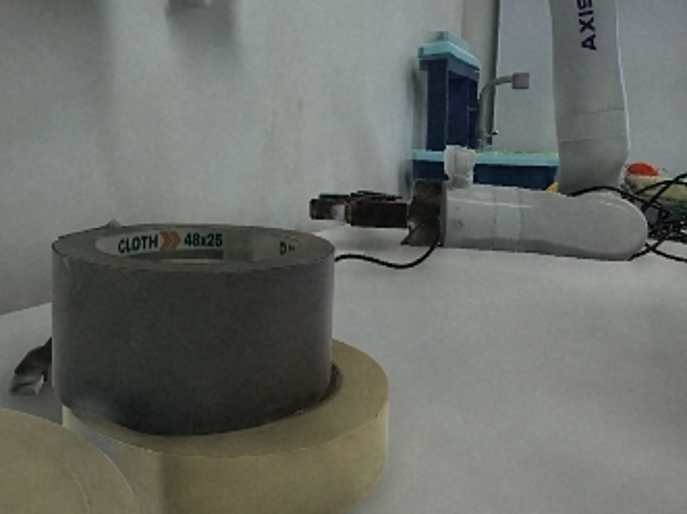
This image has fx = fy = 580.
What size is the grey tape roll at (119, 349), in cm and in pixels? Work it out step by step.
Actual size ≈ 9.1 cm
Edge pixels: (52, 322), (332, 332)
Apparent size = sqrt((332 - 52)^2 + (332 - 322)^2) = 280 px
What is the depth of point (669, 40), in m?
1.310
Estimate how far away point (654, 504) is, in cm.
18.3
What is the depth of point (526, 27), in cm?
146.1
